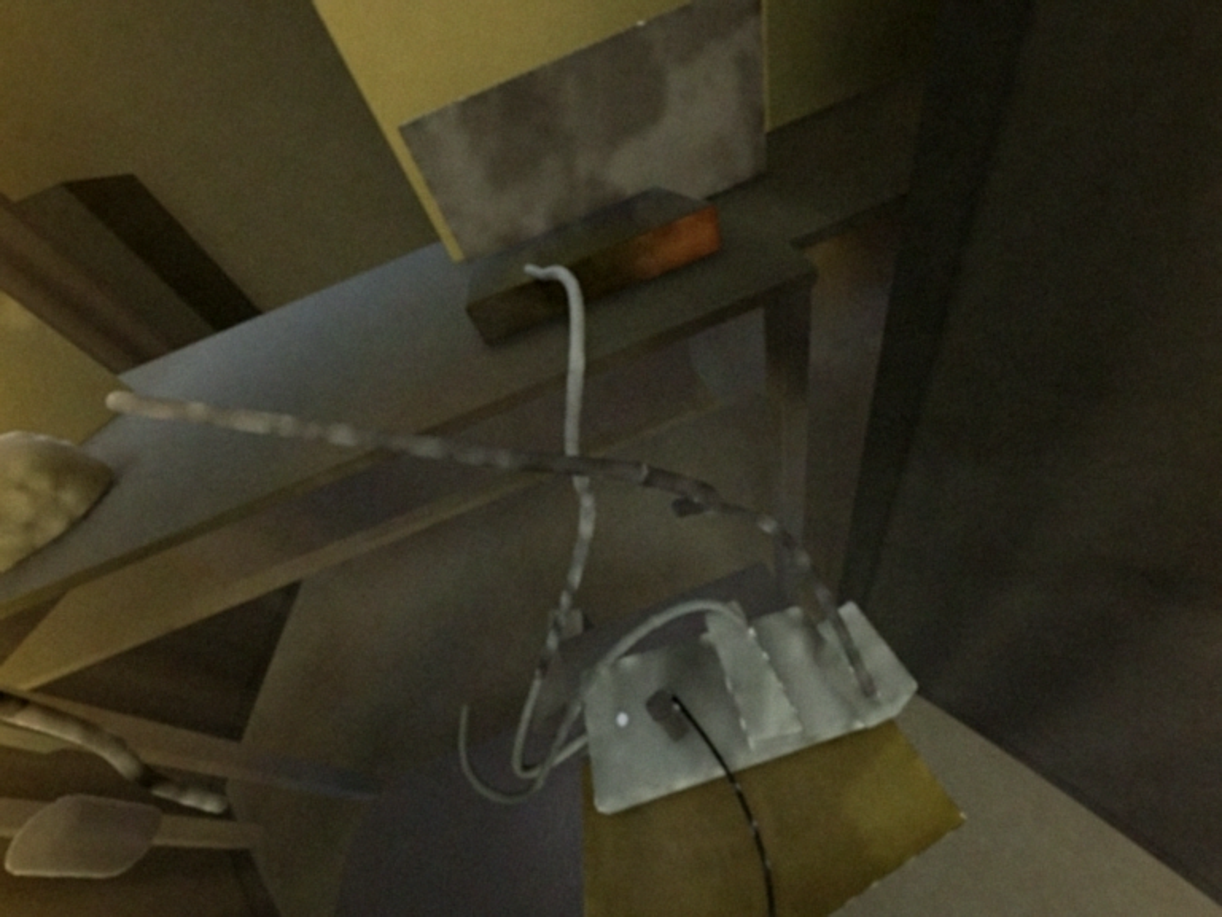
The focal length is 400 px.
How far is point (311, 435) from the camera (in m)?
0.11
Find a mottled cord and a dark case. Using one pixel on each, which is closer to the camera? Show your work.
Mottled cord: pixel (96, 731), depth ≈ 12.5 cm
Dark case: pixel (649, 220), depth ≈ 34.5 cm
Depths: 12.5 < 34.5
Answer: mottled cord
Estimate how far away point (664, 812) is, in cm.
27.6
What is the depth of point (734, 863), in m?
0.25
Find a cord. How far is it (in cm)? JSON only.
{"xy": [704, 494], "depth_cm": 11.4}
